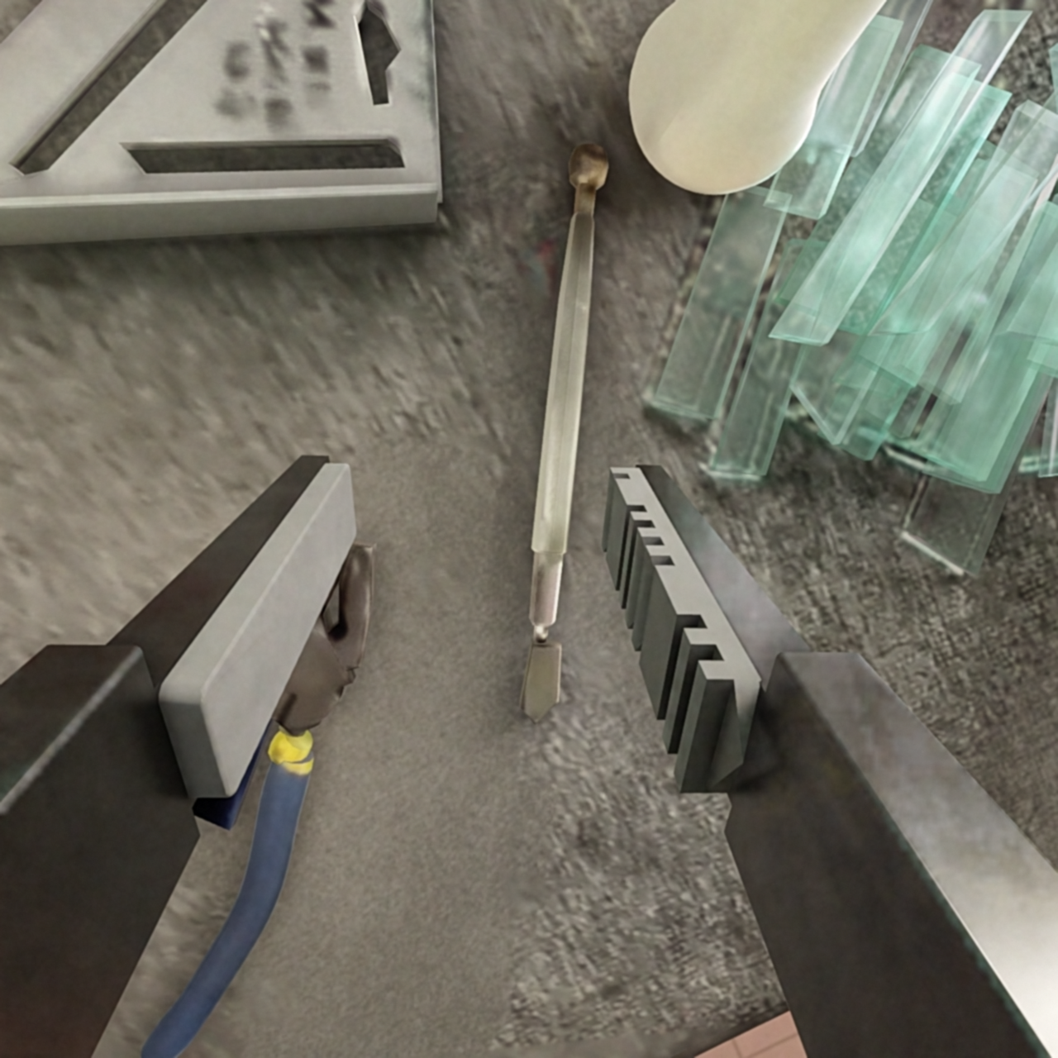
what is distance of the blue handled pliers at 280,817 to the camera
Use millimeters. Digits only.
185
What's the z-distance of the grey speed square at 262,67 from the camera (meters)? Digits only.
0.178
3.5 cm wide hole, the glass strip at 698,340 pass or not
Yes
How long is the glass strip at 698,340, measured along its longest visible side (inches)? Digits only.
3.1
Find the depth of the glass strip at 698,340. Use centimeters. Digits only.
19.6
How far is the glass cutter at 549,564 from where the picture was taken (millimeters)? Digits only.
190
